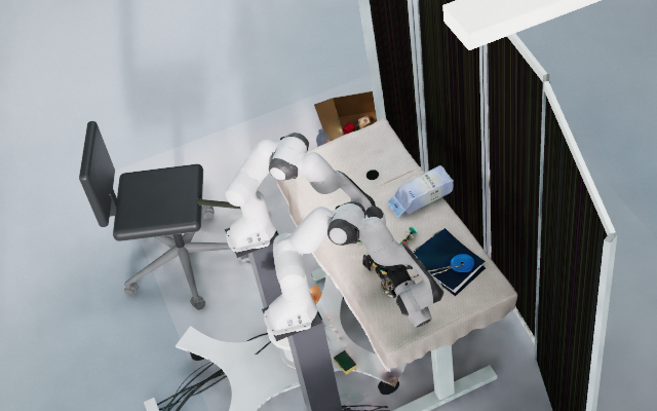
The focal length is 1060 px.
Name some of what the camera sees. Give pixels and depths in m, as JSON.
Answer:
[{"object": "dark blue spiral notebook", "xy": [435, 248], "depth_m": 4.540}, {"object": "light blue tissue pack", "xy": [421, 189], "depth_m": 4.681}, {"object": "office chair", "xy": [146, 216], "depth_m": 5.229}, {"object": "sponge", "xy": [344, 364], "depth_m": 4.875}, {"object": "blue disc", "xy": [463, 259], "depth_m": 4.458}]

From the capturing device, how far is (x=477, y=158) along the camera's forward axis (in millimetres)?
4810

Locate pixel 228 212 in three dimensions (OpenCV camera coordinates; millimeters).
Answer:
(-556, 37, 5882)

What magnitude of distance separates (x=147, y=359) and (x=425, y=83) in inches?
76.00

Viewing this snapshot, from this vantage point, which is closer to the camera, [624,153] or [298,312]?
[298,312]

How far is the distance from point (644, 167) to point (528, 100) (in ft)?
6.540

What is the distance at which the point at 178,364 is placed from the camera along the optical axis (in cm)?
523.2

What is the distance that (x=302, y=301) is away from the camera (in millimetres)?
4269

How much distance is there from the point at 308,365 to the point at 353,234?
0.898 metres

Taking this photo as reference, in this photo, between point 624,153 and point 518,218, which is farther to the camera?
point 624,153

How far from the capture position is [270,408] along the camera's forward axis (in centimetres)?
499.4

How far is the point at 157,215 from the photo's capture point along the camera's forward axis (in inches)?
205.67

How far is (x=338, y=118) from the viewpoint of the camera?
6045mm

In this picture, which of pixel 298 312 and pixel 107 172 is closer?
pixel 298 312

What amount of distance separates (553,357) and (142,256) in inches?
92.45

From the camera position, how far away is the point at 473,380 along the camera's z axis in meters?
4.922

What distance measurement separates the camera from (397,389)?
4.975 meters

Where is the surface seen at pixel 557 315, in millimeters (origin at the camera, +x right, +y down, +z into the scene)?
(928, 446, 4279)
